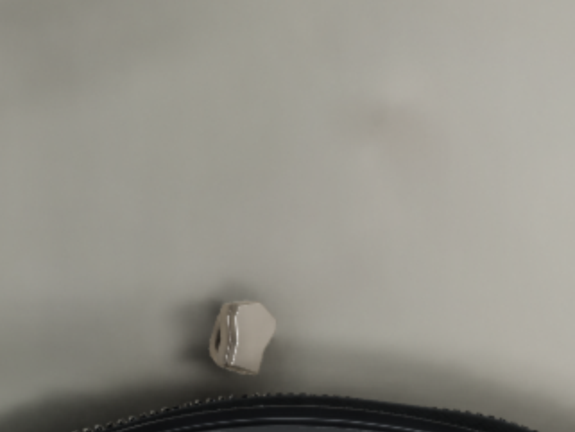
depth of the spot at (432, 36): 208 mm
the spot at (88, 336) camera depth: 189 mm
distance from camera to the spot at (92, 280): 192 mm
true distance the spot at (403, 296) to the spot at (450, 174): 23 mm
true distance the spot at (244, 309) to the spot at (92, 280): 28 mm
